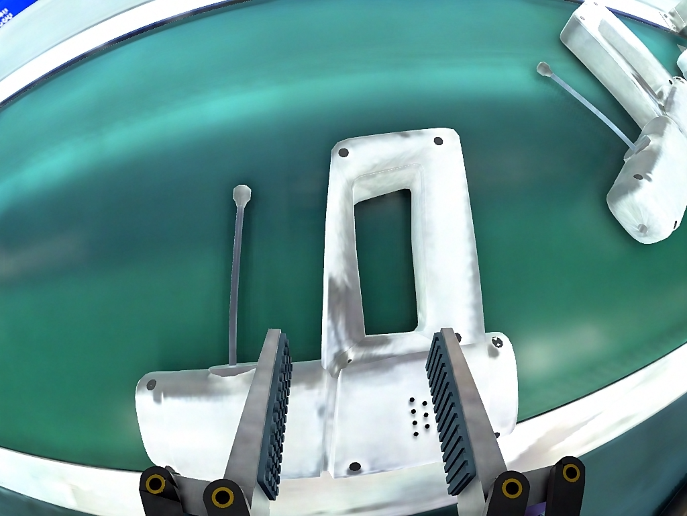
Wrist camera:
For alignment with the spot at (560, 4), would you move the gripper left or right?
Right.
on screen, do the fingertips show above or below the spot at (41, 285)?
Below.
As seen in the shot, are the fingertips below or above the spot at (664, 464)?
Above.
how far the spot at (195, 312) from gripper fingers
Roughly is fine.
Around 14 cm.
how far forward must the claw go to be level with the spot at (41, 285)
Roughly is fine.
Around 8 cm.
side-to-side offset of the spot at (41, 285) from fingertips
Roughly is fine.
Left by 27 cm.
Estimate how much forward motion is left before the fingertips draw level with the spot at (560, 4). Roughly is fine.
Around 31 cm.
